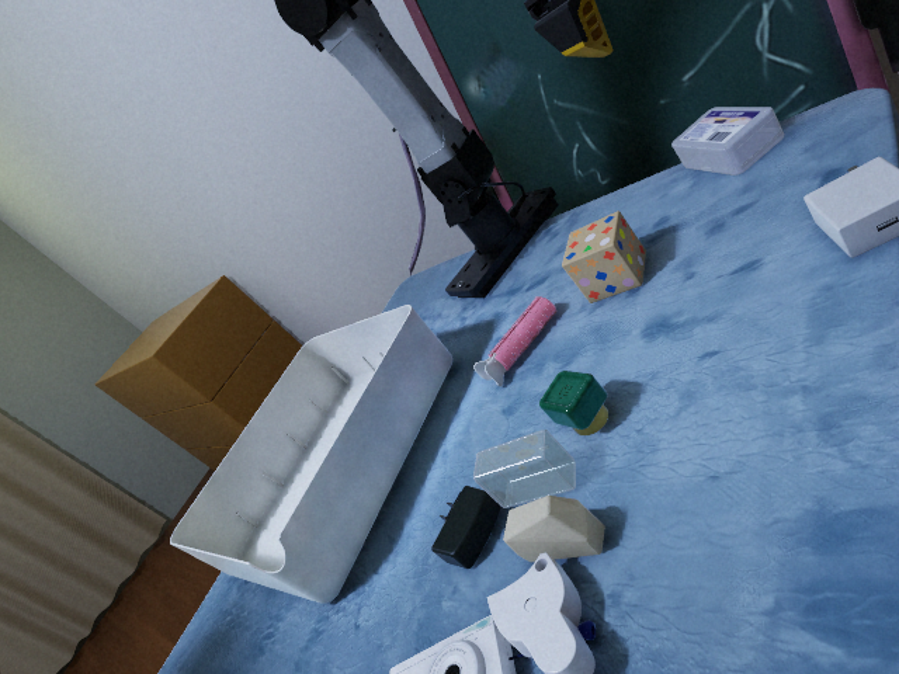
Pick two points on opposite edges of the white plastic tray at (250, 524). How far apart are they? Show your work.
True size ≈ 33.2 cm
Edges: (247, 579), (384, 311)
Size in pixels = √((384 - 247)² + (579 - 311)²) = 301 px
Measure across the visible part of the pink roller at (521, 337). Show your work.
True size ≈ 10.6 cm
Edges: (485, 379), (552, 303)
Size in pixels = √((552 - 485)² + (379 - 303)²) = 101 px
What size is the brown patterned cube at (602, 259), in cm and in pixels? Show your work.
True size ≈ 8.1 cm
Edges: (568, 275), (641, 242)
Size in pixels = √((641 - 568)² + (275 - 242)²) = 80 px
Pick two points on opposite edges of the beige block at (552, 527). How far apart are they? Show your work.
True size ≈ 6.6 cm
Edges: (504, 531), (602, 524)
Size in pixels = √((602 - 504)² + (531 - 524)²) = 98 px
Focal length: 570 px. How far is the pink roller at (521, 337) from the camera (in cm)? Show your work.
Distance = focal length · true size / size in pixels = 570 · 10.6 / 101 = 59.8 cm
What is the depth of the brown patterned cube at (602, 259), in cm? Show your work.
Distance = focal length · true size / size in pixels = 570 · 8.1 / 80 = 57.7 cm
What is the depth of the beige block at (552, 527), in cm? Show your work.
Distance = focal length · true size / size in pixels = 570 · 6.6 / 98 = 38.4 cm
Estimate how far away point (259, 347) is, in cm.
218.5
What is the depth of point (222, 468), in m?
0.713
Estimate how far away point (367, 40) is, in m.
0.622
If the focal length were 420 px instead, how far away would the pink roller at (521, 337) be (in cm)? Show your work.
Distance = focal length · true size / size in pixels = 420 · 10.6 / 101 = 44.1 cm
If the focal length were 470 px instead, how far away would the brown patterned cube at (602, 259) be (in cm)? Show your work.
Distance = focal length · true size / size in pixels = 470 · 8.1 / 80 = 47.6 cm
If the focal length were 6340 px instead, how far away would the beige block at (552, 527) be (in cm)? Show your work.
Distance = focal length · true size / size in pixels = 6340 · 6.6 / 98 = 427.0 cm
